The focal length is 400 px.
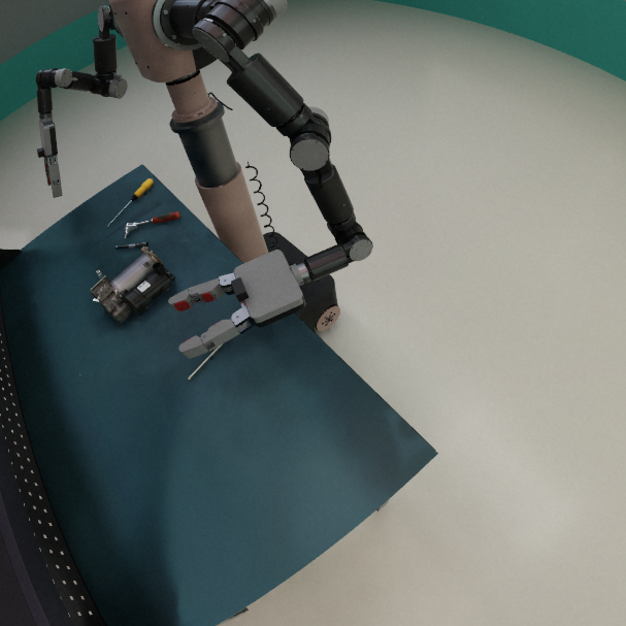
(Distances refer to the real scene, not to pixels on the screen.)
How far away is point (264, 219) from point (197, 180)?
43.64 inches

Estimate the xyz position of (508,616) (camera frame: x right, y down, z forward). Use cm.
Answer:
(72.5, 110.0, 103.3)

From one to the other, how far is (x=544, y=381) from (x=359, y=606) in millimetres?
1186

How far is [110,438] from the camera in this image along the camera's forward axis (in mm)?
811

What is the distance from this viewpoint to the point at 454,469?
1.39 meters

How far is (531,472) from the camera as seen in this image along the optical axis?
132.6 centimetres

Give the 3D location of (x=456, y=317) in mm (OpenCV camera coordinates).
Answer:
(664, 20, 1766)

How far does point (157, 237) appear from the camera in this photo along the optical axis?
3.839 ft

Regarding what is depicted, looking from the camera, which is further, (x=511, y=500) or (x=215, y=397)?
(x=511, y=500)

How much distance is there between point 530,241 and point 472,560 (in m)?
1.62

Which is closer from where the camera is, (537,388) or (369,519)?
(369,519)

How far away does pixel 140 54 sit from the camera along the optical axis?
2.516 feet

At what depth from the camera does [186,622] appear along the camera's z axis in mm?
574

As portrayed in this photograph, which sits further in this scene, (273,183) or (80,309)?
(273,183)

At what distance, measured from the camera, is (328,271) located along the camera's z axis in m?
0.82

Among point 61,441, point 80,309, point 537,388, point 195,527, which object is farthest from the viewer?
point 537,388

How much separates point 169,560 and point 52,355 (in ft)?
2.22

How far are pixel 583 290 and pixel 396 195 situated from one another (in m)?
1.20

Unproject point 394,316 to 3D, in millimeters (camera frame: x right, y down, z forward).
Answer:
(376, 14, 1814)

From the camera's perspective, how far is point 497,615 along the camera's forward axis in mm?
1045

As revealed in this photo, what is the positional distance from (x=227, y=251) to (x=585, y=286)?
1.80m

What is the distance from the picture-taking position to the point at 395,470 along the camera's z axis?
71.0cm

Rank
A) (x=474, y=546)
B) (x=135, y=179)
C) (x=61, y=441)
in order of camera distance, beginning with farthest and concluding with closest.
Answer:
(x=135, y=179) → (x=474, y=546) → (x=61, y=441)
